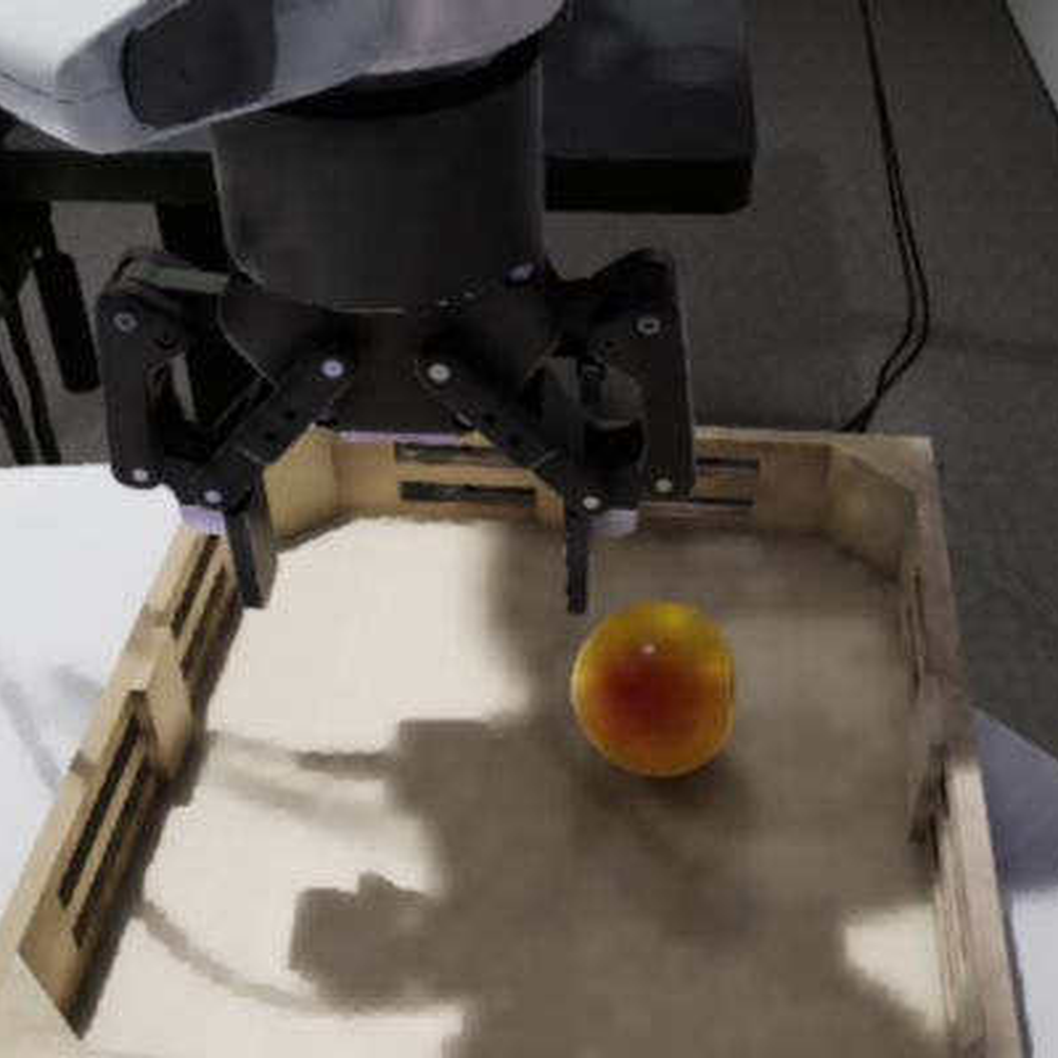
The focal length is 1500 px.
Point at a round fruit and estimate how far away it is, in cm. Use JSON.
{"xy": [665, 712], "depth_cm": 48.2}
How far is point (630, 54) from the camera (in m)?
0.833
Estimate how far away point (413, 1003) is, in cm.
45.7
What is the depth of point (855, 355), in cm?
204.0
